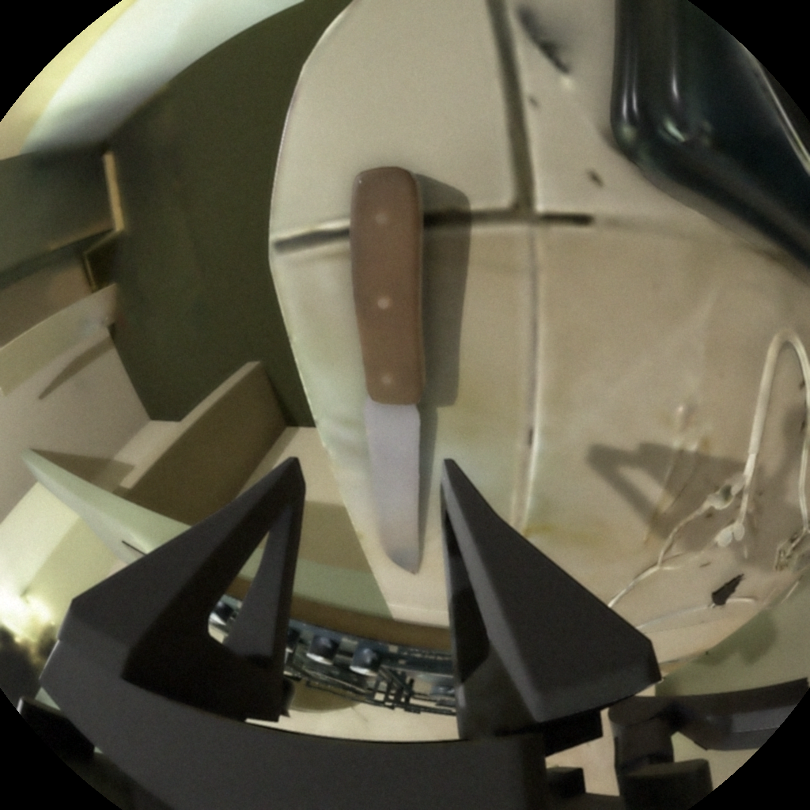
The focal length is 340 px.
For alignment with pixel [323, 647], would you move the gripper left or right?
Left.
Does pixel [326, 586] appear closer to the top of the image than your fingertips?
No.
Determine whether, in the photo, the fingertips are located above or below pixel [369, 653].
Above.
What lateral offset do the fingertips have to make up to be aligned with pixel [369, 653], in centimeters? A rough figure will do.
4 centimeters left.
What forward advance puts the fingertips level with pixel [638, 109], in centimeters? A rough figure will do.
About 5 centimeters.
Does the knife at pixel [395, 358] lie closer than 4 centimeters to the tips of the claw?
No.
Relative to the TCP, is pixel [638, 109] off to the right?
Yes.
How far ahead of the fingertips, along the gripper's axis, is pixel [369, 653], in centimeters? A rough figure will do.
About 4 centimeters.
